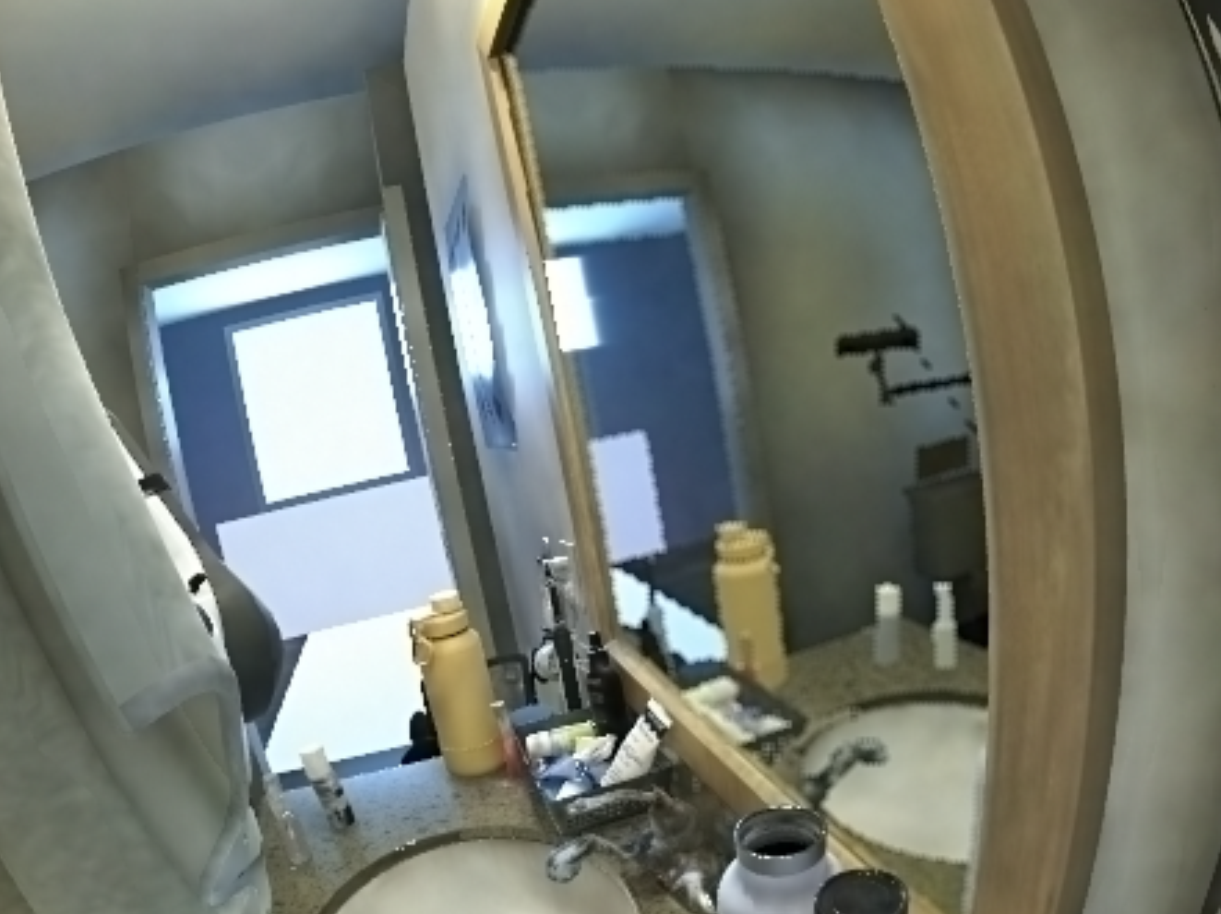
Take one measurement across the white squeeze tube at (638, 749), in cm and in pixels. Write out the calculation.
True size ≈ 9.2 cm
Edge pixels: (621, 781), (661, 711)
Size in the image = √((661 - 621)² + (781 - 711)²) = 81 px
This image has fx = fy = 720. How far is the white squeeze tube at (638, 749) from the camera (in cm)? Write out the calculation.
Depth = focal length · true size / size in the image = 720 · 9.2 / 81 = 81.8 cm
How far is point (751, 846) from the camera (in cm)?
35.7
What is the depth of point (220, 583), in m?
0.399
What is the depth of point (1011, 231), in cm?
21.1
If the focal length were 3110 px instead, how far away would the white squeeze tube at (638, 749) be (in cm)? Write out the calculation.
Depth = focal length · true size / size in the image = 3110 · 9.2 / 81 = 353.2 cm
